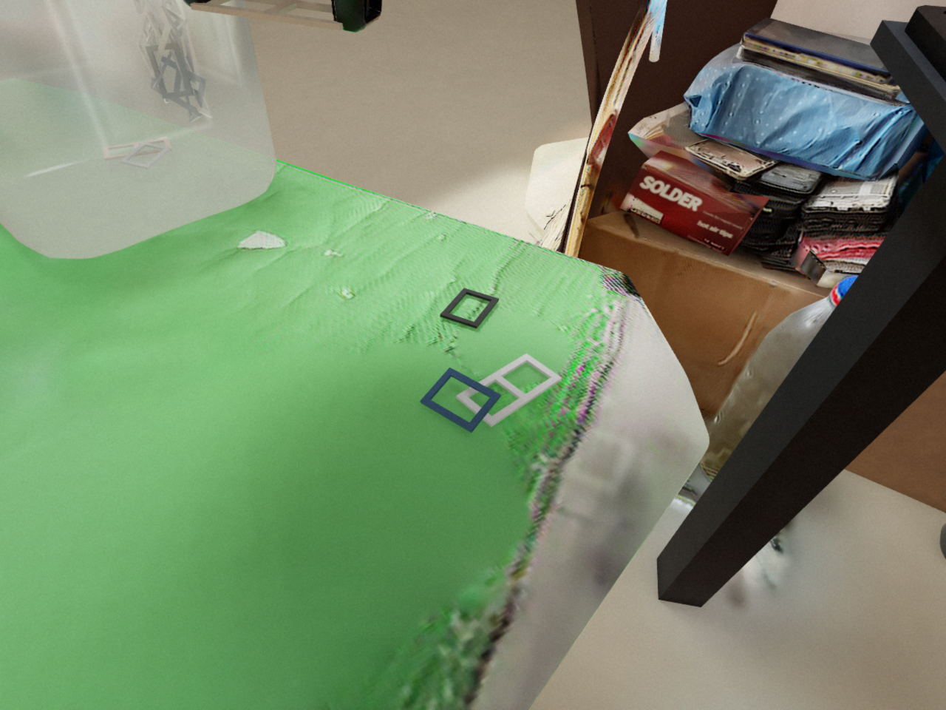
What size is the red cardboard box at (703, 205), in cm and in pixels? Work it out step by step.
Actual size ≈ 13.2 cm
Endpoints: (636, 176), (750, 226)
Size in pixels = √((750 - 636)² + (226 - 176)²) = 124 px
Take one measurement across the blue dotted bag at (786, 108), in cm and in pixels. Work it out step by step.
Actual size ≈ 24.3 cm
Endpoints: (694, 81), (917, 148)
Size in pixels = √((917 - 694)² + (148 - 81)²) = 233 px
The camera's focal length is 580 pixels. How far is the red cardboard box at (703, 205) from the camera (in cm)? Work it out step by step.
Distance = focal length × actual size / size in pixels = 580 × 13.2 / 124 = 61.7 cm
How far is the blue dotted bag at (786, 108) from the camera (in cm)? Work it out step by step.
Distance = focal length × actual size / size in pixels = 580 × 24.3 / 233 = 60.5 cm
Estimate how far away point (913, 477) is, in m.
0.683
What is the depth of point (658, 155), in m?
0.649
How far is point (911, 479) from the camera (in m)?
0.686
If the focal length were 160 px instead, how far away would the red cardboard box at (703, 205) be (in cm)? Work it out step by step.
Distance = focal length × actual size / size in pixels = 160 × 13.2 / 124 = 17.0 cm
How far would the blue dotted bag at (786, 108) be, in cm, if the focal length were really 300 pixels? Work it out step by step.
Distance = focal length × actual size / size in pixels = 300 × 24.3 / 233 = 31.3 cm
